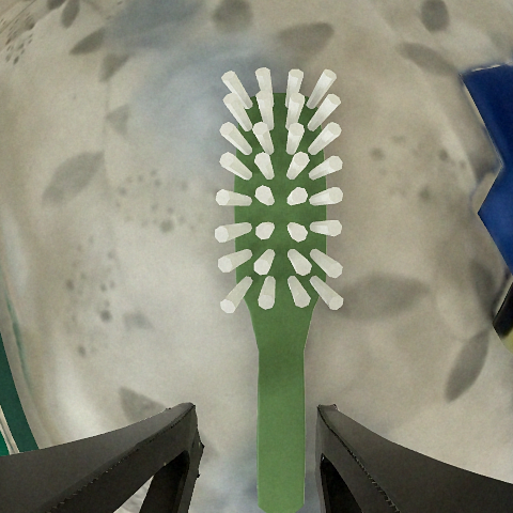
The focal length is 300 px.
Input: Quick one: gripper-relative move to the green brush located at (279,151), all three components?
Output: 0.2 inches to the right, 2.9 inches up, 0.6 inches forward
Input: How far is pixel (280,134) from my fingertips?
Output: 3.2 inches
